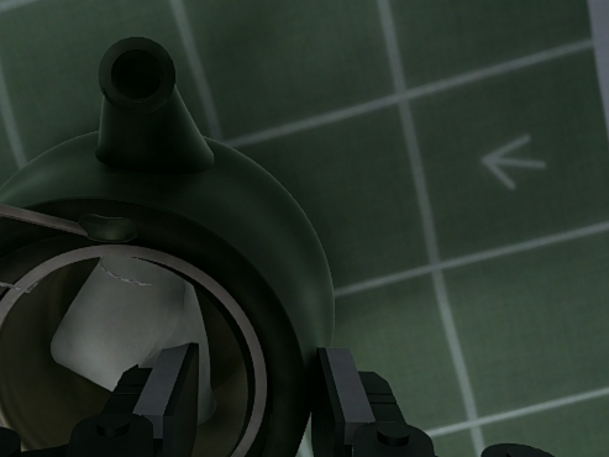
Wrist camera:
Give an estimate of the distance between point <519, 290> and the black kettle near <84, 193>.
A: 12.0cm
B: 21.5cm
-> A
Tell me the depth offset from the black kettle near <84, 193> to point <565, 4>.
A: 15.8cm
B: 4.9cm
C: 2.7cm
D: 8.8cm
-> B
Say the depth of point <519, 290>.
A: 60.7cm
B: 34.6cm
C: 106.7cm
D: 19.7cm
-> D
